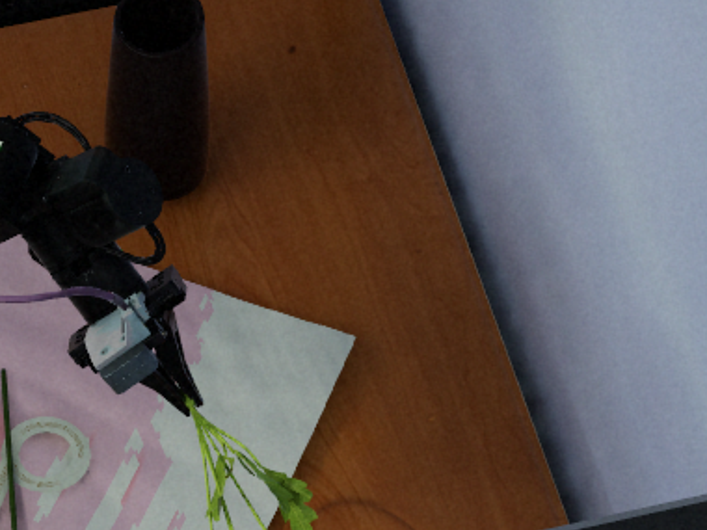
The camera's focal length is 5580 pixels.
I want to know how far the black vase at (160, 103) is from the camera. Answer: Measured from the camera, the black vase at (160, 103) is 15.6 feet away.
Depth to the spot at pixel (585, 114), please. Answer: Relative to the camera, the spot at pixel (585, 114) sits at a depth of 14.6 feet.
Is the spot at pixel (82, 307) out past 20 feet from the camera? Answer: no
